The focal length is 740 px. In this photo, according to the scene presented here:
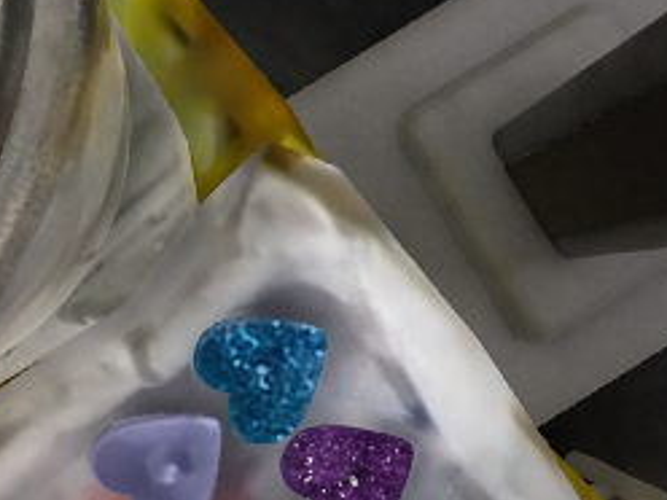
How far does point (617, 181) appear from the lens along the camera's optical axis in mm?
649

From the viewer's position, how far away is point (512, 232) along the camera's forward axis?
2.778 feet

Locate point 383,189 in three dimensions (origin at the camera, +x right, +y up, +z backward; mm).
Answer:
(55, 68, -874)

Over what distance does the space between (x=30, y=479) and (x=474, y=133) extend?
718 millimetres

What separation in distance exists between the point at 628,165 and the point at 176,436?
51.6cm

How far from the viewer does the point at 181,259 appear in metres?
0.197

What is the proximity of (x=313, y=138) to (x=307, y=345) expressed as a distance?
0.679 m

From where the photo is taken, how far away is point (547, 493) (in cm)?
20.8

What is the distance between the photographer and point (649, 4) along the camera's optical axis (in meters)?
0.923

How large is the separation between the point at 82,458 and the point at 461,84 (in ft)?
2.424

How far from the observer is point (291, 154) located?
20.3 centimetres

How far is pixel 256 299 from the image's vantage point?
214 mm

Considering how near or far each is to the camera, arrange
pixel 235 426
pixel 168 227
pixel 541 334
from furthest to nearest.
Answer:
pixel 541 334 > pixel 235 426 > pixel 168 227

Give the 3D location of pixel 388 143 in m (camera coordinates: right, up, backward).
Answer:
(0.061, 0.121, -0.878)

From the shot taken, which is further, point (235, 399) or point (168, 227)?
point (235, 399)

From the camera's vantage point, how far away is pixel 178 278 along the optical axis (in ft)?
0.650

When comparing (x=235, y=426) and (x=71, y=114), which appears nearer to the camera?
(x=71, y=114)

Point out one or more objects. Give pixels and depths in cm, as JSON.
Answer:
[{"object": "blue glitter heart candle", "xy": [278, 364], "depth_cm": 20.8}, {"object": "purple glitter heart candle", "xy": [364, 482], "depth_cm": 20.9}]
